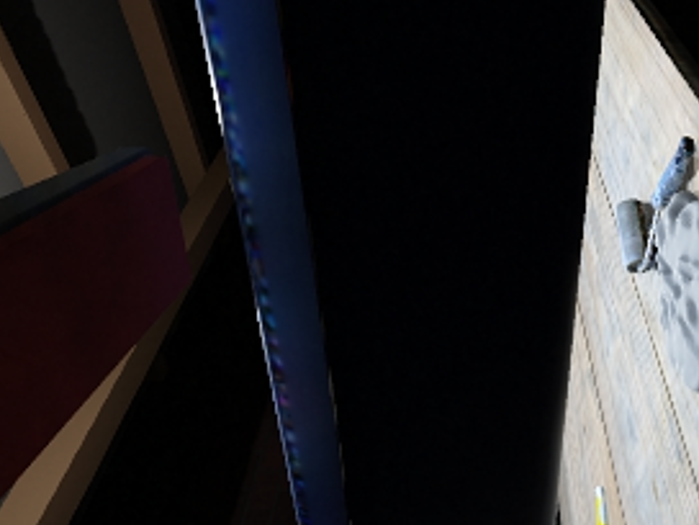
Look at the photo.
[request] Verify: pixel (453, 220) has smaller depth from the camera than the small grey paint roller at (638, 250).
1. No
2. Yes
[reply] 2. Yes
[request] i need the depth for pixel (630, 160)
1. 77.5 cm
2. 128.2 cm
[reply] 1. 77.5 cm
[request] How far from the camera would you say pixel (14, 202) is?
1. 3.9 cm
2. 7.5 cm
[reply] 2. 7.5 cm
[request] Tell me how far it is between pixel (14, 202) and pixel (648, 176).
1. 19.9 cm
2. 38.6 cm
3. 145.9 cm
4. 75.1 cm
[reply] 4. 75.1 cm
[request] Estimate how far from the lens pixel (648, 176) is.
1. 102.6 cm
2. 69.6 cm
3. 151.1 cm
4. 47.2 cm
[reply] 2. 69.6 cm
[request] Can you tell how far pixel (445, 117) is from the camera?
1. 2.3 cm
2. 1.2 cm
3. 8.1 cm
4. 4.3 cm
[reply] 3. 8.1 cm
